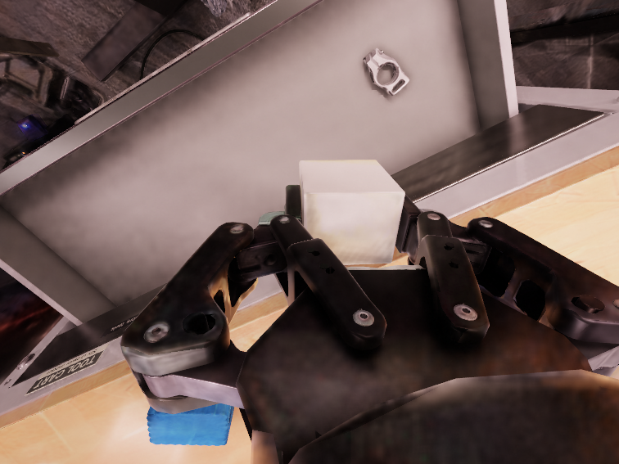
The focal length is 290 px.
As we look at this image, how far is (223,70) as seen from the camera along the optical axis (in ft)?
1.050

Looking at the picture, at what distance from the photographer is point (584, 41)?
92.4 centimetres

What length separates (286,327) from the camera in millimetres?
73

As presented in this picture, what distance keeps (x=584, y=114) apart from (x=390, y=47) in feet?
0.636

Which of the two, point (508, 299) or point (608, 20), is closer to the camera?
point (508, 299)

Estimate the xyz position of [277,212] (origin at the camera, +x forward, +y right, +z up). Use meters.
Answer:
(0.132, -0.015, 0.009)

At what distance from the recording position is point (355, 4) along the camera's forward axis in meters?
0.299

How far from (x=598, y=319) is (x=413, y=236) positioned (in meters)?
0.062

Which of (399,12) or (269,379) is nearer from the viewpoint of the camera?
(269,379)

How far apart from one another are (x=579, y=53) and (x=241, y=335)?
53.35 inches

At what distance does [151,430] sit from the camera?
0.232 meters

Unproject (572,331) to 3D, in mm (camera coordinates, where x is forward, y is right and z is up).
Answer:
(77, 71, -27)

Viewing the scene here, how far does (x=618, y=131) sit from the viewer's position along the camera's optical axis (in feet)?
0.665

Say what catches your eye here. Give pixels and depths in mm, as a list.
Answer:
- silver clamp (371, 59): 314 mm

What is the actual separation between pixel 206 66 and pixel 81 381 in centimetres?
30.9

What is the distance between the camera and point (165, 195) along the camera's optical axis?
385mm

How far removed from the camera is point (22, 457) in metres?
0.293

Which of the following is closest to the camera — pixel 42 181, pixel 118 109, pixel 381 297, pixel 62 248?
pixel 381 297
